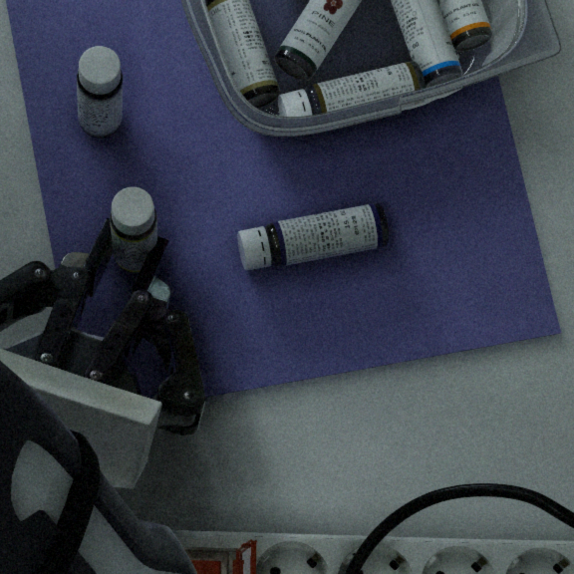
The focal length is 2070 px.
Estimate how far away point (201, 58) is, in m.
1.137
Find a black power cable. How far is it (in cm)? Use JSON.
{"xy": [383, 528], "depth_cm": 99.4}
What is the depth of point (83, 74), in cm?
104.5
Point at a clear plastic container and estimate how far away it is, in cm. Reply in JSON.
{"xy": [523, 24], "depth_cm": 109.1}
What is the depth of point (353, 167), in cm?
112.7
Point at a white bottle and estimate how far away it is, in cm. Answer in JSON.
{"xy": [312, 27], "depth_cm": 111.9}
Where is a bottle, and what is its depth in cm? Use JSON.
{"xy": [100, 117], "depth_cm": 108.6}
